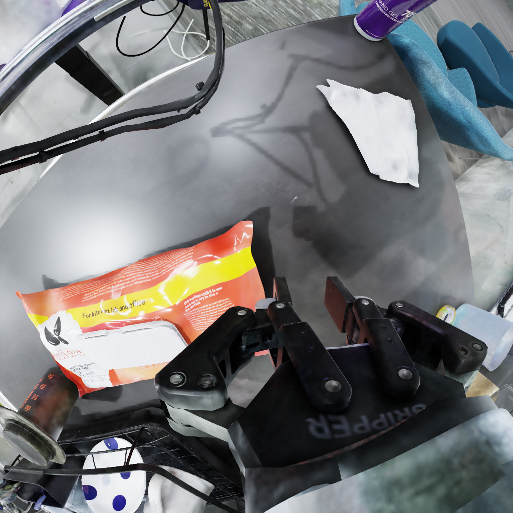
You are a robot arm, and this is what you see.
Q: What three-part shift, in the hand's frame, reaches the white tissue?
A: Right: 114 mm, up: 132 mm, forward: 130 mm
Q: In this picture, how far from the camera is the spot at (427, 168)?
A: 278 mm
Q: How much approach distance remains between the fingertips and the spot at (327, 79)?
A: 126 mm
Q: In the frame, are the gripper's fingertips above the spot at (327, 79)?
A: Nope
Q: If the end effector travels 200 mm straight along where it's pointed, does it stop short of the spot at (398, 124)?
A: Nope
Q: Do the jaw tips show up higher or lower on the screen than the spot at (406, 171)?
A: Lower
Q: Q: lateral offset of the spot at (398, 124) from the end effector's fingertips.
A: Right: 149 mm
